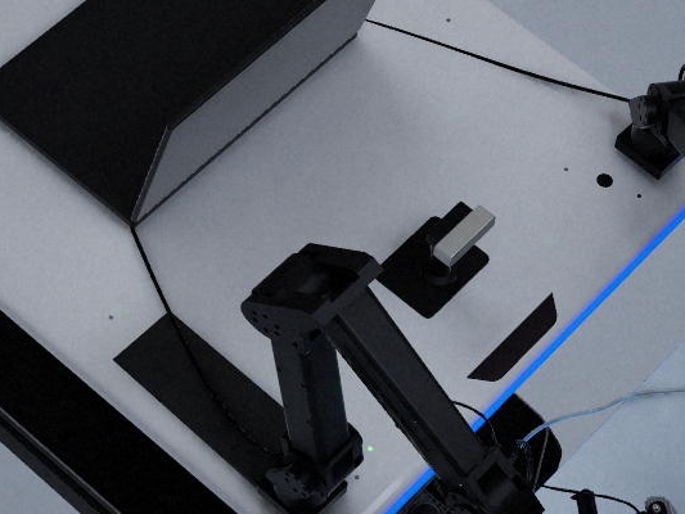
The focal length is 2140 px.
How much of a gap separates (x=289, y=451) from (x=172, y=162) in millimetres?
359

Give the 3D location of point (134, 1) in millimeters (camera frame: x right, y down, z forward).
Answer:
(-246, -301, 2528)

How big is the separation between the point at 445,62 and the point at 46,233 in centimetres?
51.9

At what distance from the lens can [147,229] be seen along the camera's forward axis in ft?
7.83

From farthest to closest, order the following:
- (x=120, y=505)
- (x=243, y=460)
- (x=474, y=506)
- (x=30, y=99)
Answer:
(x=120, y=505) → (x=30, y=99) → (x=243, y=460) → (x=474, y=506)

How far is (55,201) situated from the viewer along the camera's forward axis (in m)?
2.40

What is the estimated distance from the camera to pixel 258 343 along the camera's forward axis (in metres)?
2.32

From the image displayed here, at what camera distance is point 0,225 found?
2379mm

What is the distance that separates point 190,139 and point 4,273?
0.27 m

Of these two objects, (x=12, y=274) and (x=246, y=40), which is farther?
(x=246, y=40)

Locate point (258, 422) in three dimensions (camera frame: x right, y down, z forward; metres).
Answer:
(-0.088, 0.175, 2.262)

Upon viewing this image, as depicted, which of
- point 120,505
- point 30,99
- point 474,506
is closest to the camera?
point 474,506

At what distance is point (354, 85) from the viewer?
2509 mm

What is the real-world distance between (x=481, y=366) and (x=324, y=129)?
35.2cm

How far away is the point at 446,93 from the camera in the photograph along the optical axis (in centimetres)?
251.1

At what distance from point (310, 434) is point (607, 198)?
22.46 inches

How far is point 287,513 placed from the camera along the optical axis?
219.3 cm

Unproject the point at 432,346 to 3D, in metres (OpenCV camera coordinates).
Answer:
(0.098, 0.097, 2.331)

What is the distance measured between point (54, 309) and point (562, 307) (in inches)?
21.99

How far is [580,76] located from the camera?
2.54 m

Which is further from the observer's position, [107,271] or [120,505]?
[120,505]

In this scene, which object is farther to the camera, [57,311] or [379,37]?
[379,37]

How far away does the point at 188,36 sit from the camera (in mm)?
2506
